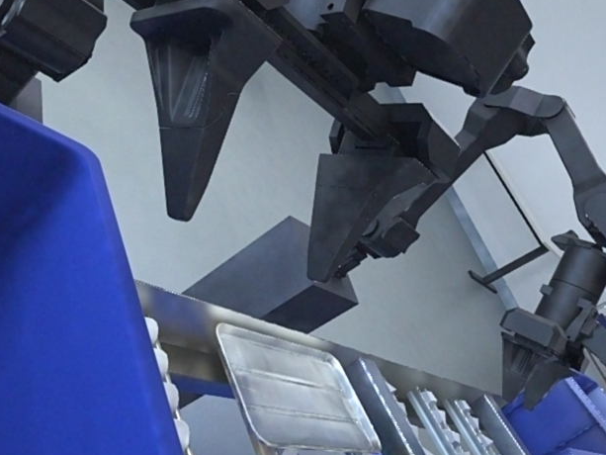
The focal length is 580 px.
* **foreground pick, the silver tray @ [303, 401] vs the surface at [47, 374]:** The surface at [47, 374].
* **foreground pick, the surface at [251, 273] vs the surface at [26, 440]:** The surface at [26, 440].
* **foreground pick, the surface at [486, 452] vs the surface at [314, 235]:** The surface at [314, 235].
* **foreground pick, the surface at [306, 14] vs the surface at [194, 2]:** The surface at [194, 2].
* **the surface at [486, 452] to the silver tray @ [303, 401] straight line:** 56.5 centimetres.
